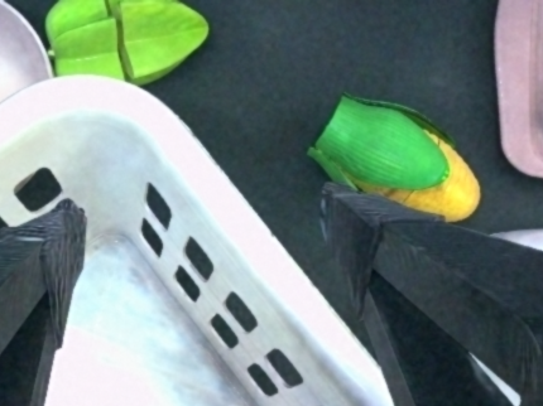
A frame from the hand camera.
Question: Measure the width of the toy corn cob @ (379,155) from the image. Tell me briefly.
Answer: The real width of the toy corn cob @ (379,155) is roughly 3.4 centimeters.

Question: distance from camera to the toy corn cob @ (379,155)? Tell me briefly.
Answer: In camera coordinates, the toy corn cob @ (379,155) has a depth of 29.8 centimeters.

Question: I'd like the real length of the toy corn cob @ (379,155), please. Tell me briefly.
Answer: End to end, the toy corn cob @ (379,155) spans about 5.5 centimeters.

